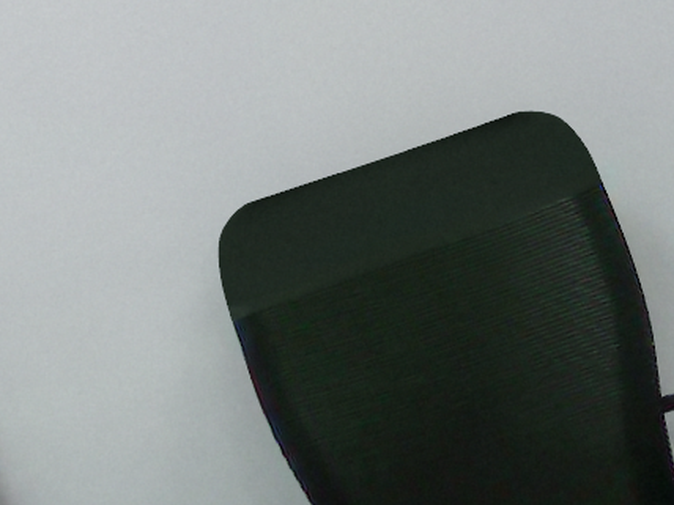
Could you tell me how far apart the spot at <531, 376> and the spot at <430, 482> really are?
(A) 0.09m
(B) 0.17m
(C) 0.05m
B
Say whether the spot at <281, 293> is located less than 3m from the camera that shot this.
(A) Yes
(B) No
A
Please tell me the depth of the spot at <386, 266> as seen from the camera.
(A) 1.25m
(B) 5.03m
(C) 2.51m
A
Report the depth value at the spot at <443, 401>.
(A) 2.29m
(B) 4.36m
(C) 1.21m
C
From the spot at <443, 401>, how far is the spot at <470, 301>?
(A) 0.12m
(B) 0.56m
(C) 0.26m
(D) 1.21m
A
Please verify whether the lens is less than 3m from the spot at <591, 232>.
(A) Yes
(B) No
A
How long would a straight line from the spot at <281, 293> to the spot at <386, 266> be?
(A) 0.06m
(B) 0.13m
B
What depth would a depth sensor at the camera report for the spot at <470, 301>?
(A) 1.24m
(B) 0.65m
A
